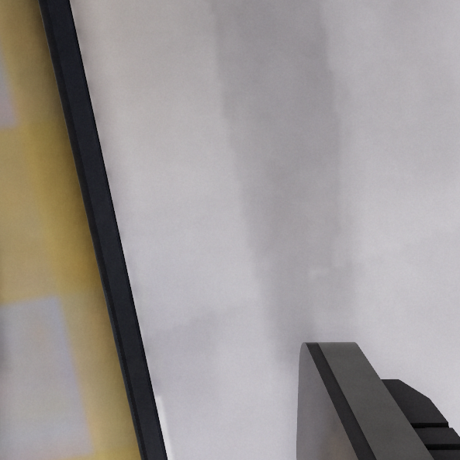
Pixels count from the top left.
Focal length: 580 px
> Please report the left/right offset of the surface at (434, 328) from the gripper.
Right by 0.047 meters
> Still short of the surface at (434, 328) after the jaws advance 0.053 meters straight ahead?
No
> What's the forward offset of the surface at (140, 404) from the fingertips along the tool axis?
Approximately 0.014 meters
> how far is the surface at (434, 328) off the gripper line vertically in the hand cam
Up by 0.005 meters
